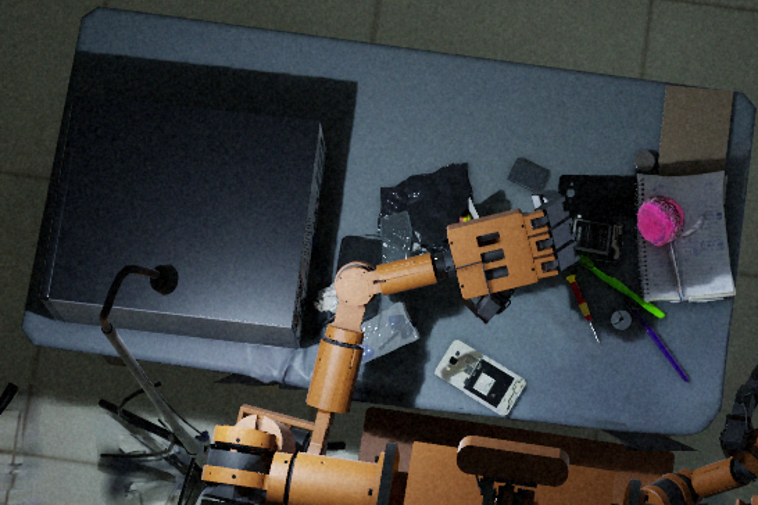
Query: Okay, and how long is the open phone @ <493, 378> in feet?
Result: 0.5ft
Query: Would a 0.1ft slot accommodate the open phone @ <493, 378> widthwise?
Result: No
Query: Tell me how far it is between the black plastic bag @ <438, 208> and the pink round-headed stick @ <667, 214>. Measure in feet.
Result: 1.3ft
